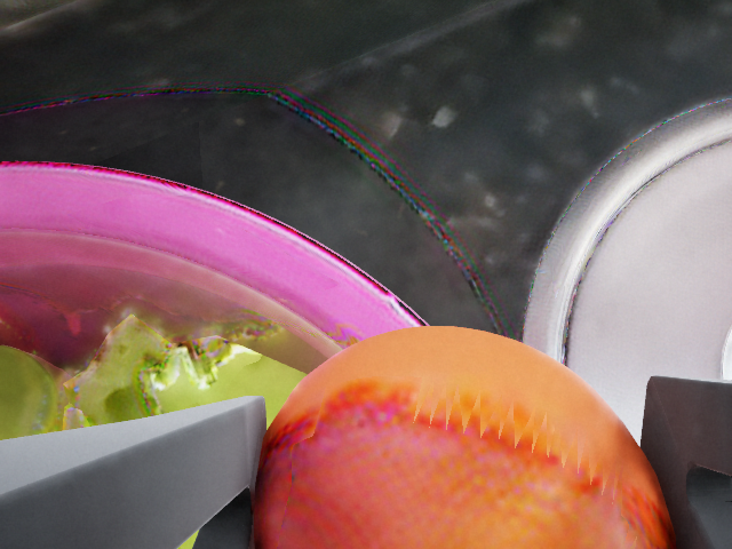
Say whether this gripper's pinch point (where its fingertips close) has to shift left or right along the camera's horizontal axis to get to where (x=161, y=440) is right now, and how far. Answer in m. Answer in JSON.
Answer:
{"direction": "left", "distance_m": 0.028}

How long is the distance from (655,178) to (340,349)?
163 mm

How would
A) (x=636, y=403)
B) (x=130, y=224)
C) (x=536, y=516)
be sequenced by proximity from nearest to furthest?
(x=536, y=516) < (x=130, y=224) < (x=636, y=403)

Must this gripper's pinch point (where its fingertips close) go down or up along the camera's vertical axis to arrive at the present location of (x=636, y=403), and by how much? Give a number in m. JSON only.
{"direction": "down", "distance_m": 0.026}

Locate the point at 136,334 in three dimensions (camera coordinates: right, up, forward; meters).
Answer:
(-0.067, -0.018, 0.217)

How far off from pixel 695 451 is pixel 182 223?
14.1 centimetres

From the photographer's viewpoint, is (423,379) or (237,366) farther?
(237,366)

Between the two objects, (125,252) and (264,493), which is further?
(125,252)

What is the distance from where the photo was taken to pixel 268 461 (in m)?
0.09

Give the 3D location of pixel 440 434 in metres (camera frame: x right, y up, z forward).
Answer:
(0.008, -0.018, 0.082)

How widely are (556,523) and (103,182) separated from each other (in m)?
0.15

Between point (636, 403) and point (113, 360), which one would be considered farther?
point (636, 403)

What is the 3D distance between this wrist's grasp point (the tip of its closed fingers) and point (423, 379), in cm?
1.9

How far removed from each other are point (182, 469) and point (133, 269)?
169 millimetres

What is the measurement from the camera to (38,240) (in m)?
0.20

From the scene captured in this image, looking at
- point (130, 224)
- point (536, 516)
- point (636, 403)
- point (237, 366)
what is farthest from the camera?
point (636, 403)

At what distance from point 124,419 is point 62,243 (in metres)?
0.05

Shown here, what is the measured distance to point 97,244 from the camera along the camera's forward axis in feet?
0.66

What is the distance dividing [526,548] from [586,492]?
0.033 feet

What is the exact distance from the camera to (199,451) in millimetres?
66

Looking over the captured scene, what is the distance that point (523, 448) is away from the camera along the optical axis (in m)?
0.08

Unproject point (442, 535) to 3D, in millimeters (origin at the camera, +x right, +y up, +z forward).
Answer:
(8, -27, 76)

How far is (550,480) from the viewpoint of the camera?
80 millimetres

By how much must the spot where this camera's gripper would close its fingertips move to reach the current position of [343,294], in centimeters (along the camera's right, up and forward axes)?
(-1.8, 1.7, 8.7)

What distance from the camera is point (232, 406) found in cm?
8.3

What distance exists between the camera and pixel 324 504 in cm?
8.1

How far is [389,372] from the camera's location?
90mm
